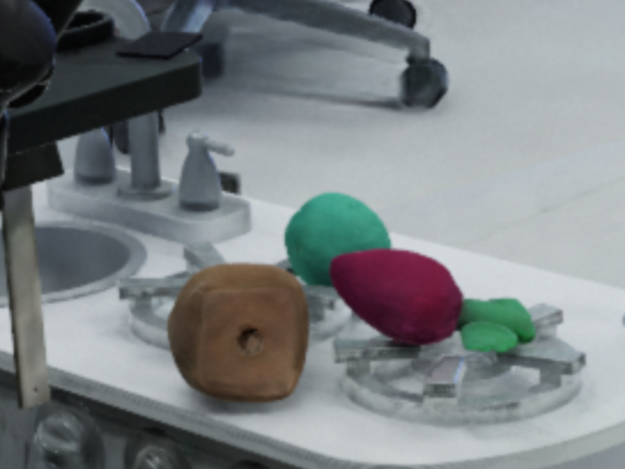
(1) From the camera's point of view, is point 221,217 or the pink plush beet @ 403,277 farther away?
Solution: point 221,217
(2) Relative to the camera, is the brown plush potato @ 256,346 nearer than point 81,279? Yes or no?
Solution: yes
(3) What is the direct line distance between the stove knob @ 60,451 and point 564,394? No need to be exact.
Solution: about 1 ft
